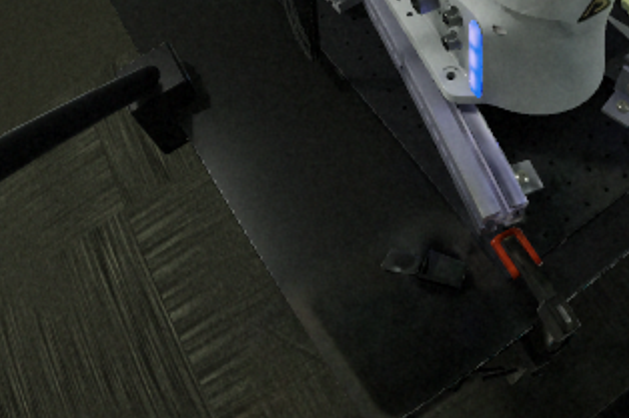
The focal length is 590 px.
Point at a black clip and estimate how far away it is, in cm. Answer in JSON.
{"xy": [437, 271], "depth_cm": 48.9}
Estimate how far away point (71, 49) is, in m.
1.649
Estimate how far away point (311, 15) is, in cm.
49.5
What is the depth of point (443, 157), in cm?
51.1
